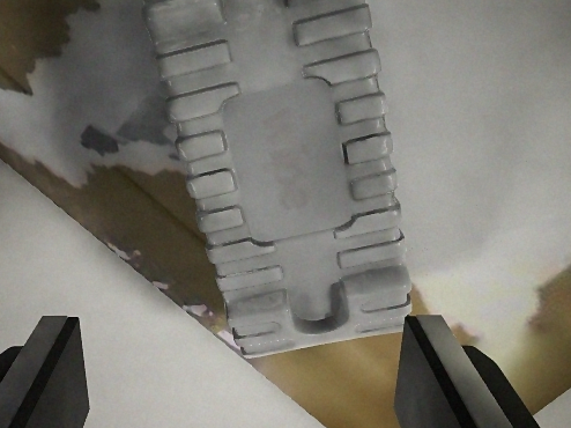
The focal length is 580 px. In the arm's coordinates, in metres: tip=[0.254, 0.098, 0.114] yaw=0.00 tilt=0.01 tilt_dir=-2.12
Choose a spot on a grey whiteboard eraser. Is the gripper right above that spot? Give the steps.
Grey whiteboard eraser: at (284, 184)
Spot straight below the gripper: (243, 264)
Gap right in the picture ≈ 0.011 m
Gap up in the picture ≈ 0.024 m
Picture right, in the arm's axes = (cos(yaw), sin(yaw)) = (cos(0.00), sin(0.00)) = (1.000, 0.000)
Picture up, in the arm's axes = (-sin(yaw), cos(yaw)) = (0.000, 1.000)
Move = gap right × picture right + gap up × picture up = 0.011 × (1.000, 0.000) + 0.024 × (0.000, 1.000) = (0.011, 0.024) m
New position = tip + move = (0.254, 0.098) + (0.011, 0.024) = (0.265, 0.122) m
Distance to move = √(0.011² + 0.024²) = 0.026 m
Lined up (within 0.02 m)? 0.026 ≥ 0.02, so no
